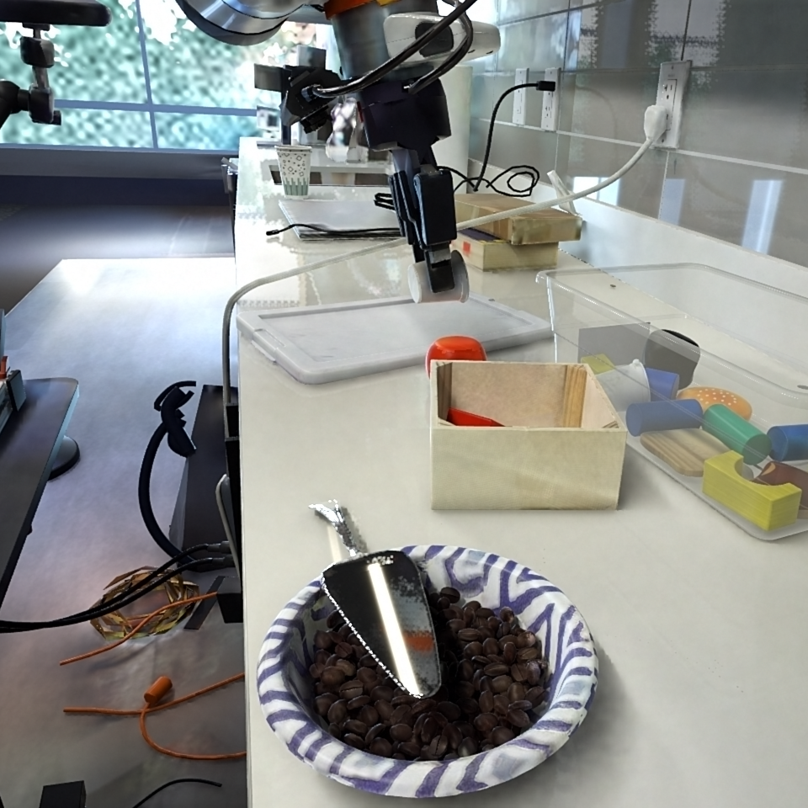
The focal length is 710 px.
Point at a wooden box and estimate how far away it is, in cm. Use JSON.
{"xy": [581, 444], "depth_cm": 47.7}
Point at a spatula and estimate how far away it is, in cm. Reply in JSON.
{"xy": [396, 598], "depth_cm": 33.7}
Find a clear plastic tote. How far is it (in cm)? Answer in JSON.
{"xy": [744, 426], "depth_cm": 45.7}
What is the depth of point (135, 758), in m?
1.27
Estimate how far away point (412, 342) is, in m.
0.79
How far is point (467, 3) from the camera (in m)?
0.42
